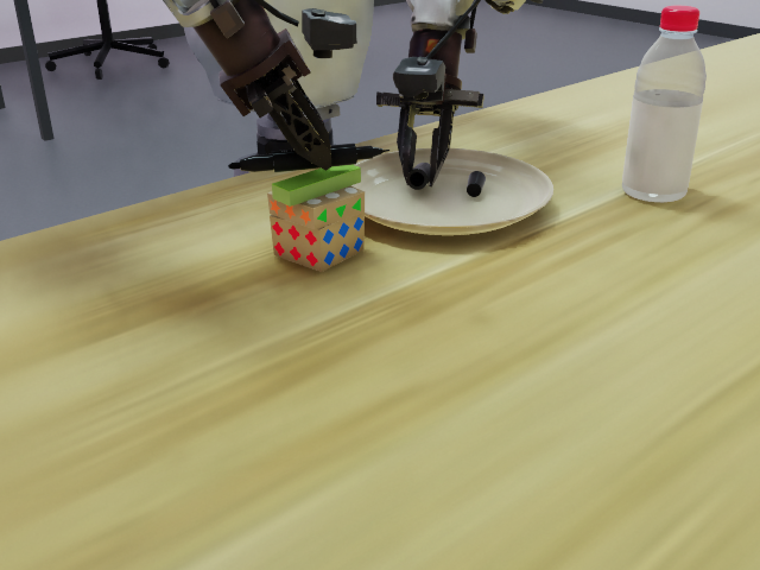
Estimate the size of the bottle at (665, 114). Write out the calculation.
Real size: about 14.9 cm
Edge pixels: (653, 201), (677, 32)
Size in pixels = sqrt((677 - 653)^2 + (201 - 32)^2) = 171 px
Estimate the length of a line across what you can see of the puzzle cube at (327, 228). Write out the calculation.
Real size: about 7.4 cm
Edge pixels: (272, 233), (364, 226)
Size in pixels = sqrt((364 - 272)^2 + (233 - 226)^2) = 92 px
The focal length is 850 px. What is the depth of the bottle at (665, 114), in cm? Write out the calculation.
Distance = focal length * real size / size in pixels = 850 * 14.9 / 171 = 74.1 cm
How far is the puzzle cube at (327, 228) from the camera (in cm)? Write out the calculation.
Distance = focal length * real size / size in pixels = 850 * 7.4 / 92 = 68.4 cm
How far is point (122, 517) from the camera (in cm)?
42.7
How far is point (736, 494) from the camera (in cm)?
43.7
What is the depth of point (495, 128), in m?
0.987
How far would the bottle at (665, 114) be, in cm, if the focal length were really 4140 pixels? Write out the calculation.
Distance = focal length * real size / size in pixels = 4140 * 14.9 / 171 = 360.7 cm
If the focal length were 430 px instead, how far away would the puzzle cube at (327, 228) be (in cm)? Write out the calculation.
Distance = focal length * real size / size in pixels = 430 * 7.4 / 92 = 34.6 cm
